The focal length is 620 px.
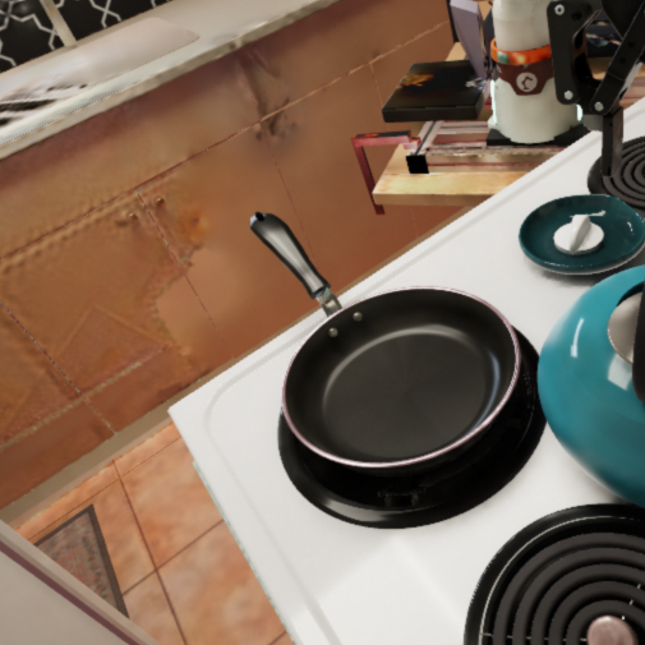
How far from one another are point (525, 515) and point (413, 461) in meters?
0.091

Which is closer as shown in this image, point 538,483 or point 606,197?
point 538,483

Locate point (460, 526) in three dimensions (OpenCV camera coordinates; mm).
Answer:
(102, 150, 458)

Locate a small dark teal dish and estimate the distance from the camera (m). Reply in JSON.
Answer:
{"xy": [539, 234], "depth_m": 0.654}

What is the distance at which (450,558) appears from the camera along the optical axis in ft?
1.456

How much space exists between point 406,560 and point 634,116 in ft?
2.134

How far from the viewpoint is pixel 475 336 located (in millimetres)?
565

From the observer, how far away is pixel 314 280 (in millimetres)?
621

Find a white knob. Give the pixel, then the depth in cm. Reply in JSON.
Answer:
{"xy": [577, 238], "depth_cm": 60.7}

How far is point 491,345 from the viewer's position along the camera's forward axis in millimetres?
548

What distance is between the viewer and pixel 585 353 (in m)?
0.411

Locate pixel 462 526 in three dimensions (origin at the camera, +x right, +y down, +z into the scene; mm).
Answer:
(104, 149, 457)

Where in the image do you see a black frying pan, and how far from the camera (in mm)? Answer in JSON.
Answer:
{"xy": [382, 373], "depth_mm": 575}

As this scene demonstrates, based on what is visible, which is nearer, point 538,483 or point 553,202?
point 538,483

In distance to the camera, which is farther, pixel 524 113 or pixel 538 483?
pixel 524 113

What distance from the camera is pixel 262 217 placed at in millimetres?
672

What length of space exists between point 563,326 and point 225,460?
0.318m

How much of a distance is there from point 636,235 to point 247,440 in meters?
0.434

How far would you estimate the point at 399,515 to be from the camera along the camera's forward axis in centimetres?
47.7

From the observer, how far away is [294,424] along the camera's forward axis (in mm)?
514
